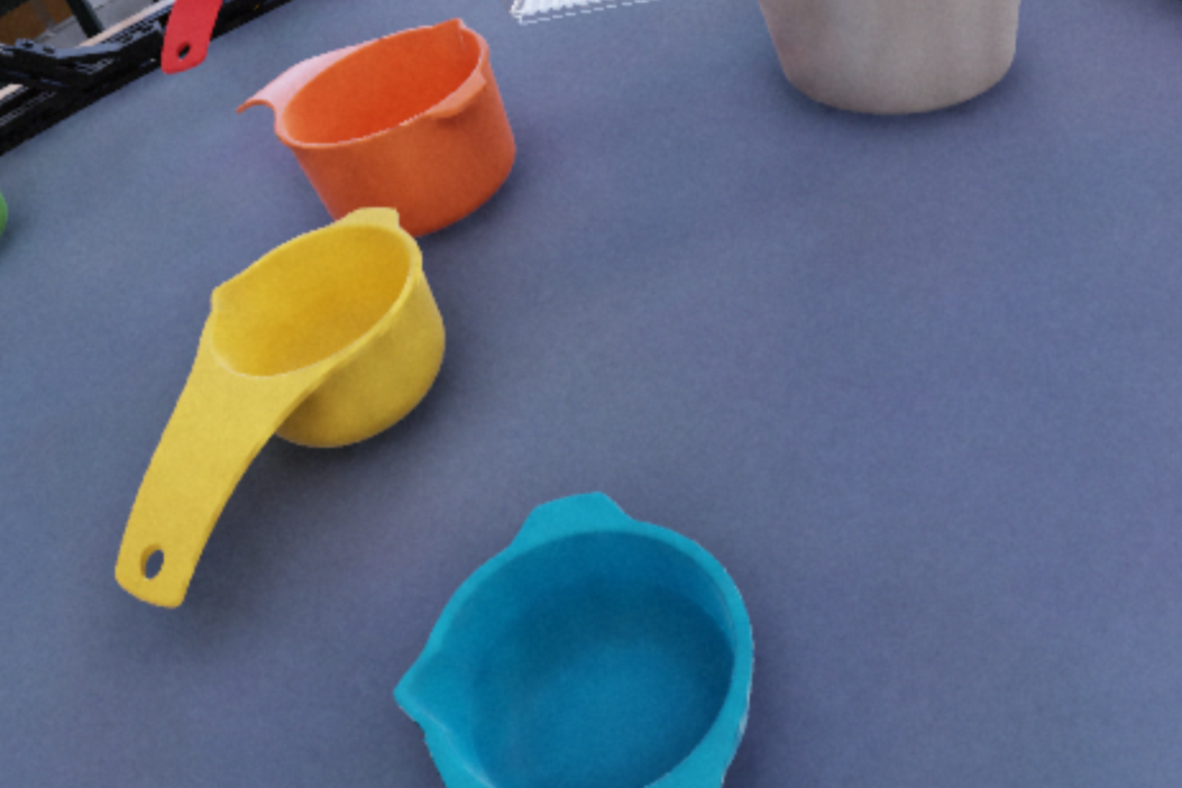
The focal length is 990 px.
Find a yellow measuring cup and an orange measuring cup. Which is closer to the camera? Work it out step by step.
Yellow measuring cup: at (321, 379), depth ≈ 26.3 cm
Orange measuring cup: at (385, 139), depth ≈ 33.2 cm
Depths: 26.3 < 33.2
Closer to the camera: yellow measuring cup
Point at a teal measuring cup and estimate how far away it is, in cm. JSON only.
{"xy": [633, 638], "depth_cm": 21.3}
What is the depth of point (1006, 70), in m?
0.31
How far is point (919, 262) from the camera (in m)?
0.27
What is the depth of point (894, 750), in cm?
17.5
